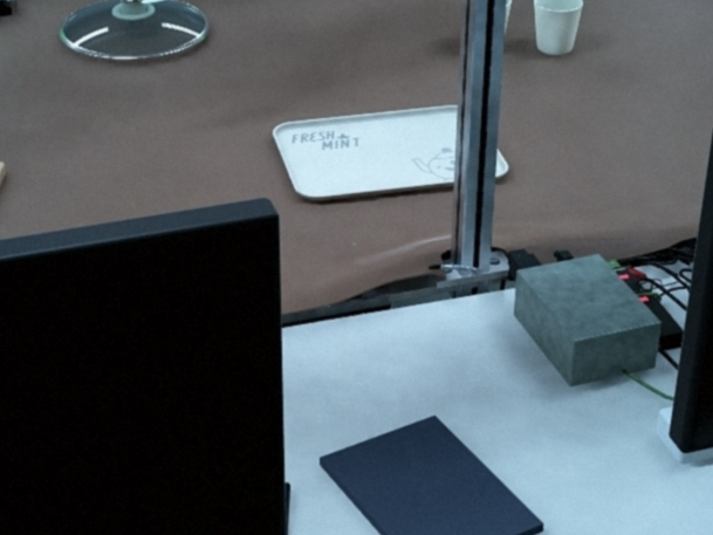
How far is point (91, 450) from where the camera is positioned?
4.409 feet

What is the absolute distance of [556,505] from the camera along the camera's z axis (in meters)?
1.71

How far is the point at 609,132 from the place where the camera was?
2.38 meters

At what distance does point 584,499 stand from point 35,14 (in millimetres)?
1435

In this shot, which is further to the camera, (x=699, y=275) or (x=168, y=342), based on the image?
(x=699, y=275)

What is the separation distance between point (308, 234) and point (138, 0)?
676mm

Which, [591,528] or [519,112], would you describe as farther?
[519,112]

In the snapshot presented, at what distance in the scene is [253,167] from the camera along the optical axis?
228.6 centimetres

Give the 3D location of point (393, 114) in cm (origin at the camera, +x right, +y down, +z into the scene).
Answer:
(5.6, -22.8, 240.4)

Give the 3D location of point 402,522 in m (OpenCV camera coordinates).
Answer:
(0.047, 0.264, 1.671)

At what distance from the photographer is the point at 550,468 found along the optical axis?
5.786 feet

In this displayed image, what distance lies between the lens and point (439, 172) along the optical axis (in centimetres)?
226.9

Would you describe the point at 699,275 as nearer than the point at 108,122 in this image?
Yes

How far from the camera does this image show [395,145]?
2334mm

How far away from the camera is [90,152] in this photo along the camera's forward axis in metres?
2.32

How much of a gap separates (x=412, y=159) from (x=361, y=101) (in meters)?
0.20

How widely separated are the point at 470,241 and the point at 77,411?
81.1cm
